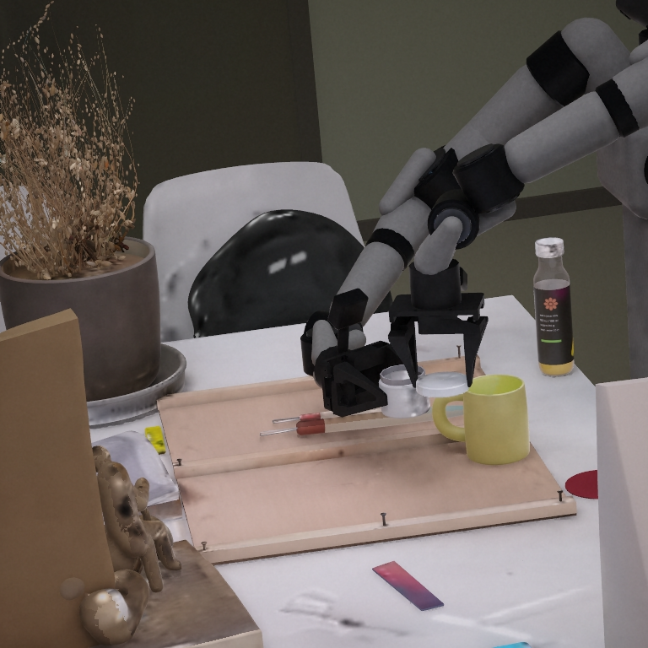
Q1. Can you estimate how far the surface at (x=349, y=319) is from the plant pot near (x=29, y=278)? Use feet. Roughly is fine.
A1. About 2 ft

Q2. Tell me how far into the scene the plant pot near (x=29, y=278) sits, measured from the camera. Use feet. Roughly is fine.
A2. About 10 ft

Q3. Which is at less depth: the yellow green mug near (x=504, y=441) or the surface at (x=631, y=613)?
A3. The surface at (x=631, y=613)

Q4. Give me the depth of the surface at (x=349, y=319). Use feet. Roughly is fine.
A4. About 9 ft

